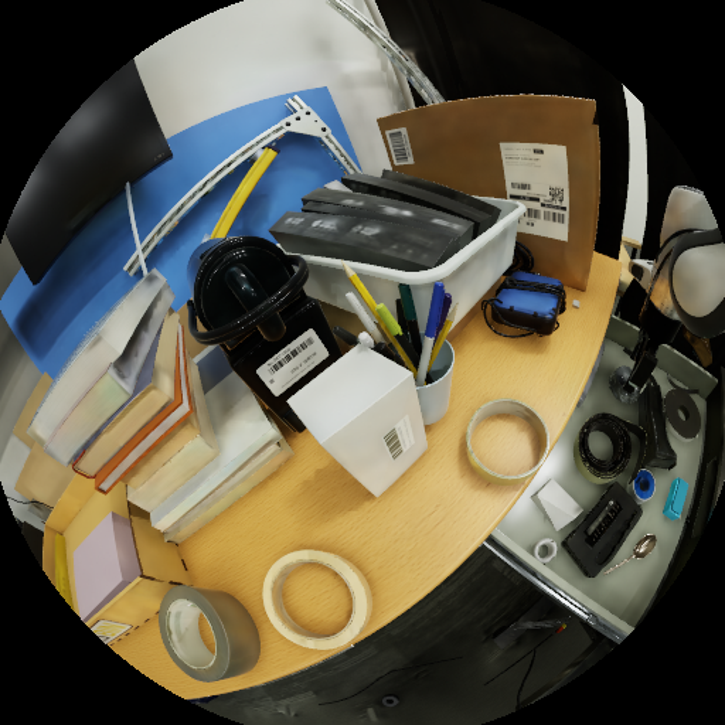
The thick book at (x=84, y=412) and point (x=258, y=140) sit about 0.734 m from each other.
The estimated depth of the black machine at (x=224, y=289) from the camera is 0.190 m.
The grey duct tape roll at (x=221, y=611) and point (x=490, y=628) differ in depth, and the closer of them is the grey duct tape roll at (x=221, y=611).
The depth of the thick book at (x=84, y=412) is 0.138 m.
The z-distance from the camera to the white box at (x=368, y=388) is 0.166 m.
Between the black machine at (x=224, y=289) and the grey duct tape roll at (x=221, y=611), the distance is 0.294 m.
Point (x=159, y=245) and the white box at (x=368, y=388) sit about 0.728 m from each other.
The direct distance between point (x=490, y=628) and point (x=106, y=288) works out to 1.722 m.
